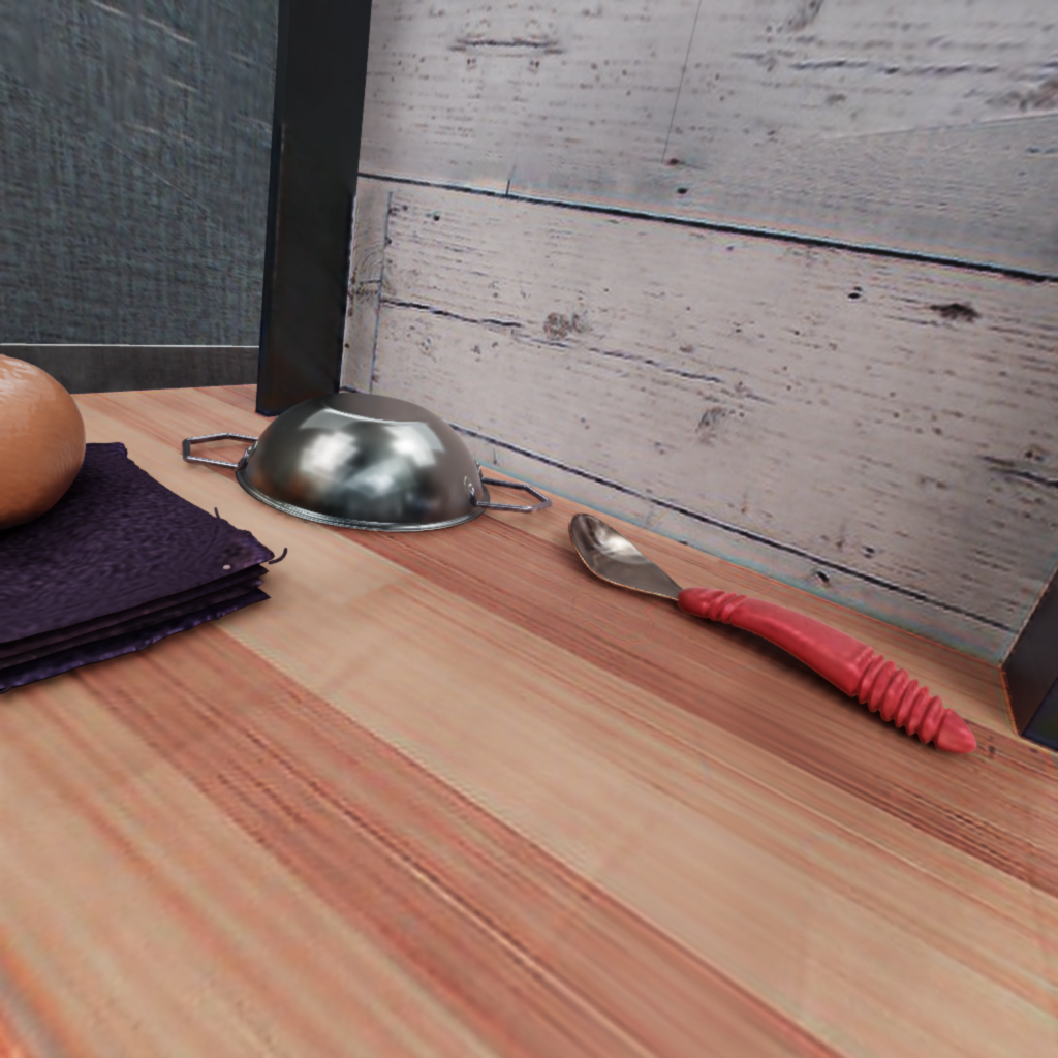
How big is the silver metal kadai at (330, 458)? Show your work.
Physical size ~ 12.4 cm
Edges: (181, 443), (482, 474)
Size in the image = sqrt((482 - 181)**2 + (474 - 443)**2) = 303 px
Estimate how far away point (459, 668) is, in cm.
15.8
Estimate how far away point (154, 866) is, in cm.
9.7
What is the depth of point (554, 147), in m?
0.256
